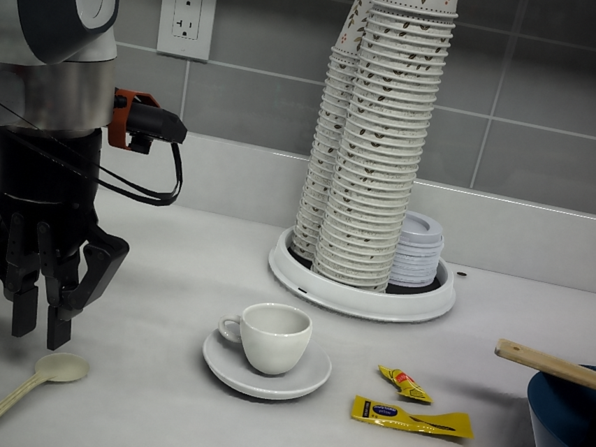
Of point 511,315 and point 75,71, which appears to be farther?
point 511,315

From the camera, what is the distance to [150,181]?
102.4cm

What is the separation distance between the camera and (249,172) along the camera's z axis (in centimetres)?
100.6

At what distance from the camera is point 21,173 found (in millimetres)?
501

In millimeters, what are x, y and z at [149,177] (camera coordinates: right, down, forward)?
(-206, -64, 1022)

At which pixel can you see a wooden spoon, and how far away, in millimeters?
(587, 381), 622 millimeters

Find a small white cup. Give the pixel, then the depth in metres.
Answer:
(266, 347), 0.632 metres

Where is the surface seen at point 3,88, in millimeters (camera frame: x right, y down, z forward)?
(-188, -86, 468)

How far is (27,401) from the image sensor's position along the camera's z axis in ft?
1.89

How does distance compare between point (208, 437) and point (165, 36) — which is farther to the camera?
point (165, 36)

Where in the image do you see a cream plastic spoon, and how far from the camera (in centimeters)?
[59,364], 61.2 centimeters

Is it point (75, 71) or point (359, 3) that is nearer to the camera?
point (75, 71)

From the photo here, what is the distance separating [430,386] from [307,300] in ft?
0.59

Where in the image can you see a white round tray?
(325, 289)

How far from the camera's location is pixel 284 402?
64.1cm

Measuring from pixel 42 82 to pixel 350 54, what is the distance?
432mm

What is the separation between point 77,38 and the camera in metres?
0.40

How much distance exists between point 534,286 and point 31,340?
2.143 feet

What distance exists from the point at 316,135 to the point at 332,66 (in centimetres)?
8.5

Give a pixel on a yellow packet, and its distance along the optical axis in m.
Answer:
(380, 418), 0.637 m

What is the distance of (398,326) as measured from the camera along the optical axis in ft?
2.67

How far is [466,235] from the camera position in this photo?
1.01 m
